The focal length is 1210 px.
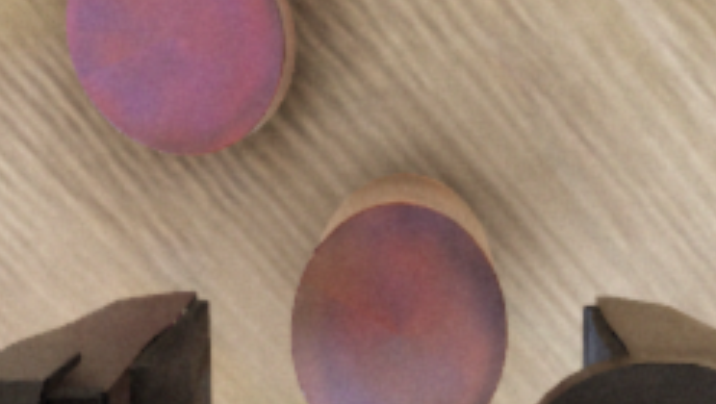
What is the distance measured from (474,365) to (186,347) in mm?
55

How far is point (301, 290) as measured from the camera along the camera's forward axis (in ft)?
0.612

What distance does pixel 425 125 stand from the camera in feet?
0.725

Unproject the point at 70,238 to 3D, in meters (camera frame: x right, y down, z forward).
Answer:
(-0.053, 0.007, 0.228)

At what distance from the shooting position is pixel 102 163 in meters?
0.225

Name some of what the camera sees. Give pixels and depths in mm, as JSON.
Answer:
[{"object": "purple red short cylinder", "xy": [160, 7], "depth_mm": 203}, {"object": "dark red cylinder", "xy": [422, 365], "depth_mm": 187}]

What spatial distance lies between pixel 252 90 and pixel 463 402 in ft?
0.205

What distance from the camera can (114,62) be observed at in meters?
0.205

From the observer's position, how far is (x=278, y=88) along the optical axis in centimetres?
20.4

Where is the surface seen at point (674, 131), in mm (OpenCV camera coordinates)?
(58, -13, 218)

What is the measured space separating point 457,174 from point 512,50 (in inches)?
0.97

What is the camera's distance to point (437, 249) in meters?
0.185

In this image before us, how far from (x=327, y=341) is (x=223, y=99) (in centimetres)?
4.6

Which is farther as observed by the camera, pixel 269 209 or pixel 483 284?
pixel 269 209

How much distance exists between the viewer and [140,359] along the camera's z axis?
5.19 inches

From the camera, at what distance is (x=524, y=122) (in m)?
0.220

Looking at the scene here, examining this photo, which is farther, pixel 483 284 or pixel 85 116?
pixel 85 116
